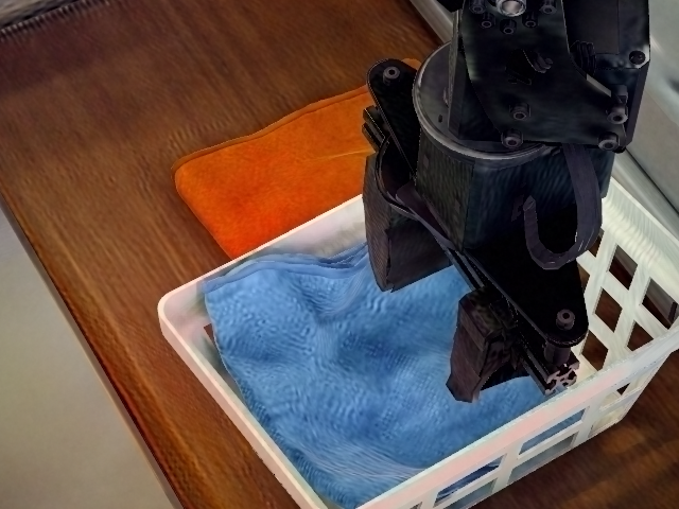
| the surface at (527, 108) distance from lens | 60.5 centimeters |
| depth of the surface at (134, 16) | 93.9 centimeters |
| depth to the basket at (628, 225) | 79.4 centimeters |
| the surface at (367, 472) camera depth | 76.9 centimeters |
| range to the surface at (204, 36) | 93.1 centimeters |
